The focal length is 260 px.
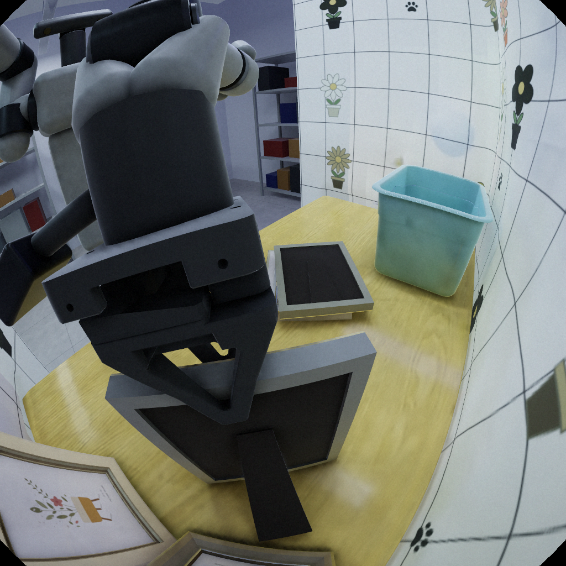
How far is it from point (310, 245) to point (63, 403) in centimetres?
53.6

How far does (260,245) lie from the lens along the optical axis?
0.208 feet

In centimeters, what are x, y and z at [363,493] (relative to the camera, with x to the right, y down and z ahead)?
(8.4, 21.8, 20.3)

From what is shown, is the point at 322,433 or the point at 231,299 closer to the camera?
the point at 231,299

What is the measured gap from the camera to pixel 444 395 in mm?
282

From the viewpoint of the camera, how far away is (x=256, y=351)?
90 millimetres

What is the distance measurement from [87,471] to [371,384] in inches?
13.99

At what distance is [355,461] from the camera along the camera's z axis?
23.4 cm

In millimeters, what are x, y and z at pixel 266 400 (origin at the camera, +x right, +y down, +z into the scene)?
(-9, 64, 134)

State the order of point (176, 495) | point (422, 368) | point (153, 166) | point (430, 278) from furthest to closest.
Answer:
point (430, 278)
point (422, 368)
point (176, 495)
point (153, 166)

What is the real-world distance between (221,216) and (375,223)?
2.293 ft

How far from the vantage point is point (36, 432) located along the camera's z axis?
0.226m

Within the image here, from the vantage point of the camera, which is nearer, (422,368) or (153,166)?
(153,166)

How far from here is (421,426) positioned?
25.4 centimetres

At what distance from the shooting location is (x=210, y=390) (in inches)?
4.51

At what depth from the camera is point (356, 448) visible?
0.807 feet

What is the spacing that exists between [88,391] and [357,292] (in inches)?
17.94
